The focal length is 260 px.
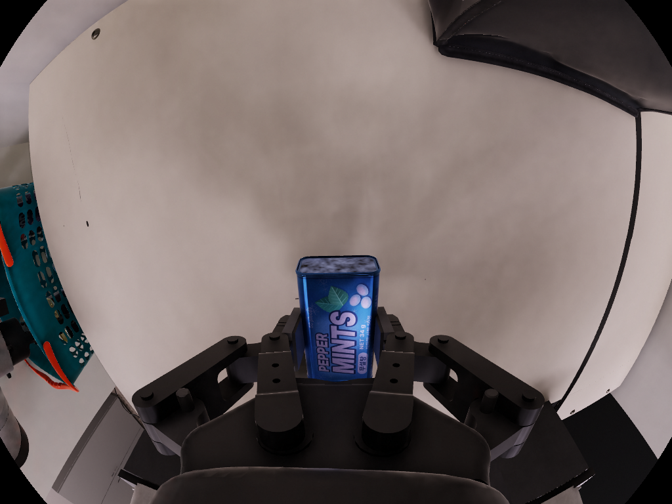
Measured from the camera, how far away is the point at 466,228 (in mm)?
194

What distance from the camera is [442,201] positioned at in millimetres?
187

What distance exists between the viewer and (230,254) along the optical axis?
0.672 ft

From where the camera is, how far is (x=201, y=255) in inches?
8.10

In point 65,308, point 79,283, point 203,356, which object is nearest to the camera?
point 203,356

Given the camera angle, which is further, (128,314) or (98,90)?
(128,314)

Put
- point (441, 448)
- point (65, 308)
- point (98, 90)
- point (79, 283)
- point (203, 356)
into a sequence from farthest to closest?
point (65, 308)
point (79, 283)
point (98, 90)
point (203, 356)
point (441, 448)

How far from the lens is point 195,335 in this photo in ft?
0.78

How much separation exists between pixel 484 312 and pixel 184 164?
0.30 meters

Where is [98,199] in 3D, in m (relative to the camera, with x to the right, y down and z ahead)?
(-0.239, -0.052, 0.186)

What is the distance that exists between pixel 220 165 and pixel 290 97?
0.07 meters

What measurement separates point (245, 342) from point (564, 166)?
0.929 ft

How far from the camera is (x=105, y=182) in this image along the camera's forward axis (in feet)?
0.59

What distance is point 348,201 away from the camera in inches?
7.42

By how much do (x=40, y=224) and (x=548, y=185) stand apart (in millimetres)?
641

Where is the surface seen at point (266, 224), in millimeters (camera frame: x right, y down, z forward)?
(-53, -21, 196)

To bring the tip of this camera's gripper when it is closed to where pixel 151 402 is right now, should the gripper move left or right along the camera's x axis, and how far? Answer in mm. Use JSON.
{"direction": "left", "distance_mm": 59}

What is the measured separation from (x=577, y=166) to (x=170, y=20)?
390 mm

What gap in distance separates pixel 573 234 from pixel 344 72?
0.26 meters

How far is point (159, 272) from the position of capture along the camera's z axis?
0.697ft

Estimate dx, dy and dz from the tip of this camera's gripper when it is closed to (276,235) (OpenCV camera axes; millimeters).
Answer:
(-47, -56, 48)

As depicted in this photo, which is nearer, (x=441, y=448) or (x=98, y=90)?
(x=441, y=448)

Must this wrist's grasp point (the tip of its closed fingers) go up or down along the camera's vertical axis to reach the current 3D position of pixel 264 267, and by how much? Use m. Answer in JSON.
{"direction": "up", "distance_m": 0.031}

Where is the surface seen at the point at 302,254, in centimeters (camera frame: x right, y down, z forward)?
(-2.6, 0.2, 20.4)

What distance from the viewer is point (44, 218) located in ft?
0.63

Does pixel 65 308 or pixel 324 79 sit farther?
pixel 65 308

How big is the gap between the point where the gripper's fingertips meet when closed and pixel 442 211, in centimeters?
11.6
